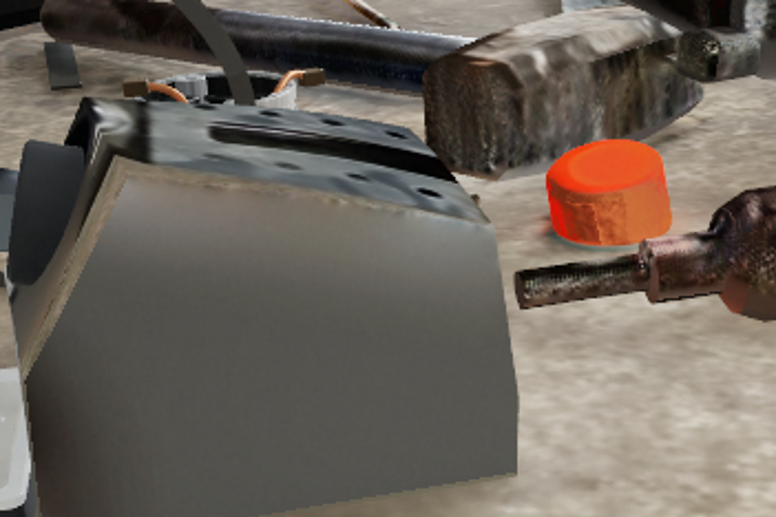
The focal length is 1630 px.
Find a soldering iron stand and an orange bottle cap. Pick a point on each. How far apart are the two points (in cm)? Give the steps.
Soldering iron stand: at (242, 354), depth ≈ 32.1 cm
Orange bottle cap: at (631, 188), depth ≈ 48.8 cm
Difference across the image ≈ 10.7 cm
Depth difference = 48.8 - 32.1 = 16.7 cm
Total distance = sqrt(difference across the image^2 + depth difference^2) = sqrt(10.7^2 + 16.7^2) = 19.8 cm
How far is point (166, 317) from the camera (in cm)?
31.1
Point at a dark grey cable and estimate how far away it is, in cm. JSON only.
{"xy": [228, 60], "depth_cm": 40.8}
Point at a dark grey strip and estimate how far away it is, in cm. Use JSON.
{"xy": [56, 60], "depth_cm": 74.7}
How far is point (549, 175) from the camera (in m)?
0.503
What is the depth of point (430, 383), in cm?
33.7
